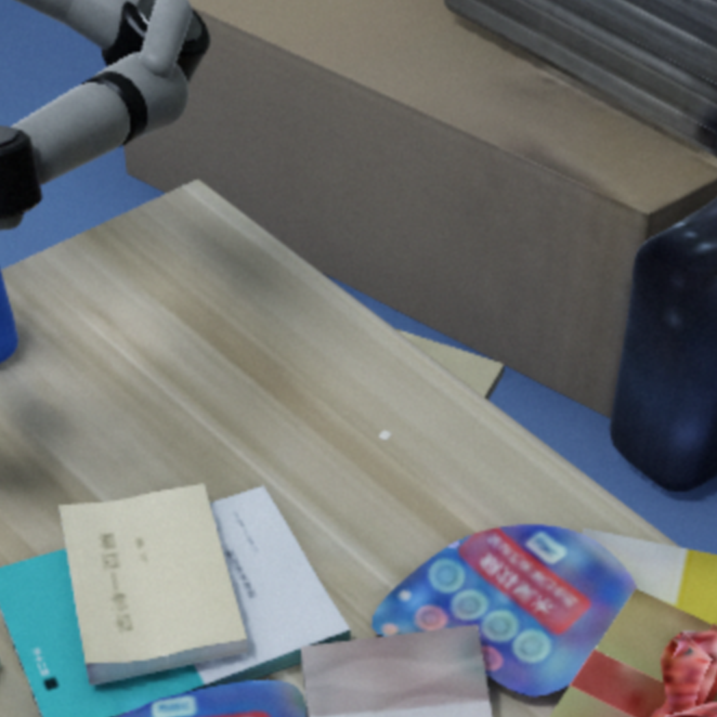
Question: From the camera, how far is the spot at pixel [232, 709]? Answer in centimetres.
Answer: Depth: 134 cm.

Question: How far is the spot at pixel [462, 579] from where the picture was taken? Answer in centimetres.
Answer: It's about 147 cm away.

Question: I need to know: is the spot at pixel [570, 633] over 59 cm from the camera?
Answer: yes

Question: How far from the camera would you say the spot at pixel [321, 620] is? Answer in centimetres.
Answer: I'd estimate 142 cm.

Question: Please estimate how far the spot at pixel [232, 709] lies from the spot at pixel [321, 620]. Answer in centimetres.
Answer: That's roughly 12 cm.

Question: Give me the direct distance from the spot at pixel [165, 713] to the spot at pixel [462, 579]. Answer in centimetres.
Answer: Somewhere around 31 cm.

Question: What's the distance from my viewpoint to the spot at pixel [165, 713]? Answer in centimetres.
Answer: Roughly 134 cm.

